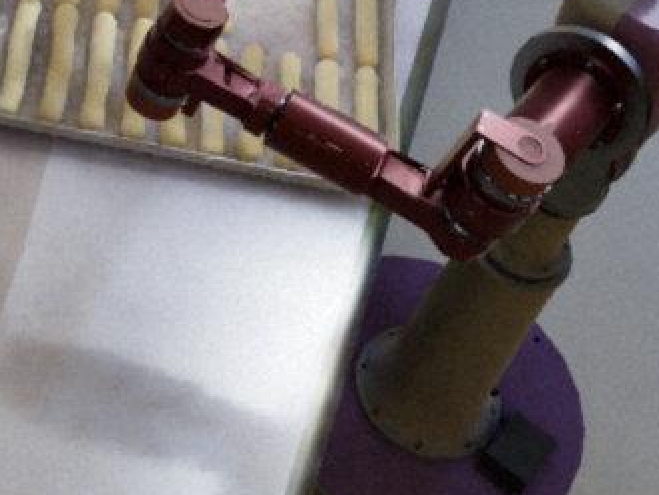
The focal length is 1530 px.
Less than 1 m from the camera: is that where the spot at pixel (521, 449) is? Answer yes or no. no
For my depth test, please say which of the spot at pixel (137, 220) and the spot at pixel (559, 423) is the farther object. the spot at pixel (559, 423)
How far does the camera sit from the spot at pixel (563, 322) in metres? around 3.15 m
